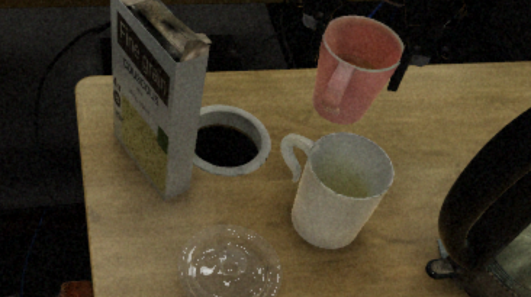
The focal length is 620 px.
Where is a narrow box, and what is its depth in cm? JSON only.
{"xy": [155, 118], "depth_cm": 50.6}
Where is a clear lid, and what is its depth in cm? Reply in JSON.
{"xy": [215, 265], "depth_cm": 52.9}
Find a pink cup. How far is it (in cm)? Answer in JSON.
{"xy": [353, 68], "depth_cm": 44.3}
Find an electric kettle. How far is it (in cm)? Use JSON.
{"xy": [520, 251], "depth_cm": 48.7}
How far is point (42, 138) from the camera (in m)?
1.487
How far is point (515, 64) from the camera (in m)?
0.749
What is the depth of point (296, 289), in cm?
53.7
